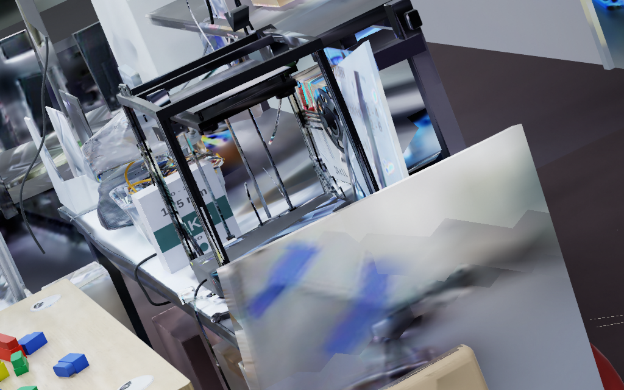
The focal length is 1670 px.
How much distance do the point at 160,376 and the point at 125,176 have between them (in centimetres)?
88.7

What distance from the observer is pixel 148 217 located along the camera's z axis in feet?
13.35

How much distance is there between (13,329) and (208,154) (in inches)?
27.38

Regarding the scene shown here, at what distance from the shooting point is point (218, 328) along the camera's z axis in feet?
11.97

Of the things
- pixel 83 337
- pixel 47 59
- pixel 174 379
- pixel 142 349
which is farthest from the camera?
pixel 47 59

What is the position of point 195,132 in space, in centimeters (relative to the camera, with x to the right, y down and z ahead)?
(-30.6, -16.4, 439.1)

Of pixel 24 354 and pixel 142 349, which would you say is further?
pixel 24 354

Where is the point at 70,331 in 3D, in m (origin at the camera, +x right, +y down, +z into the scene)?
(-0.609, 0.345, 4.219)

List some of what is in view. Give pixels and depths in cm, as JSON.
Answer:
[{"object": "grommet cap", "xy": [140, 382], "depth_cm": 367.7}, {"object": "blue block", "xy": [35, 340], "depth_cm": 418.1}, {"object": "green block", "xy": [19, 370], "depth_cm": 404.7}]

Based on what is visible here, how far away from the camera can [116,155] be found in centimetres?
434.2

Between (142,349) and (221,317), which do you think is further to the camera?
(142,349)

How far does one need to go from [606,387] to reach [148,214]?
1188 millimetres

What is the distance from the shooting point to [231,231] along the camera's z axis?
163.93 inches

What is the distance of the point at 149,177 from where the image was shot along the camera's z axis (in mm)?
4502

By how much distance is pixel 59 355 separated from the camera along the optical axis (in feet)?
13.37

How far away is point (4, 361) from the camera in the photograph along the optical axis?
420.0 cm

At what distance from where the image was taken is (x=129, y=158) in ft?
14.26

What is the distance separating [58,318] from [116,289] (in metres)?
0.82
